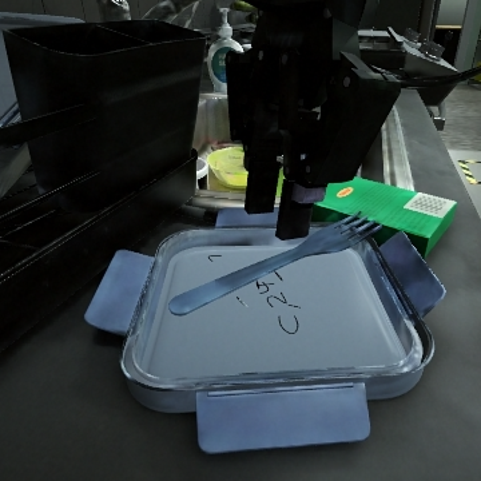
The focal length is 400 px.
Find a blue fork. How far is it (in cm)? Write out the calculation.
Location: (338, 243)
Edges: (171, 313), (374, 220)
Span in the image = sqrt((374 - 171)^2 + (313 - 220)^2) = 223 px
Physical span: about 17.1 cm
Depth = focal length * physical span / span in the image = 400 * 17.1 / 223 = 30.7 cm
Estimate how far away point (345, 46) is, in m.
0.194
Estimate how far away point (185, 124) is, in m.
0.347
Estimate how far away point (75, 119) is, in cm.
22.9
